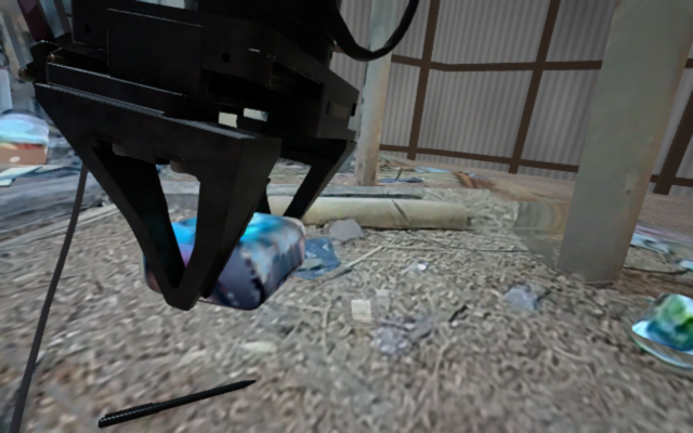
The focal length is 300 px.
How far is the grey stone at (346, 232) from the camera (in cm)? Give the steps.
True size ~ 8.7 cm
Edge pixels: (329, 237), (361, 229)
Size in the image = sqrt((361 - 329)**2 + (237 - 229)**2) = 33 px
Depth = focal length * true size / size in the image = 300 * 8.7 / 33 = 79.1 cm
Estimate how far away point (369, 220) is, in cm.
81.3
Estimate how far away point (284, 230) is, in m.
0.142
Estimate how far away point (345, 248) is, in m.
0.714
